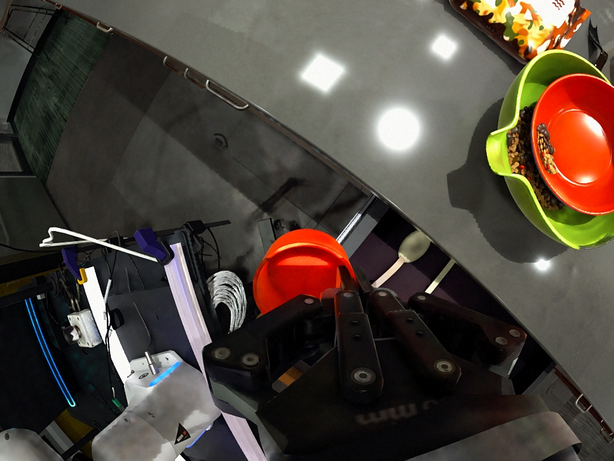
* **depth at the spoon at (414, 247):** 37.5 centimetres
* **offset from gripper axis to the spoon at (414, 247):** 13.3 centimetres to the right and 4.6 centimetres down
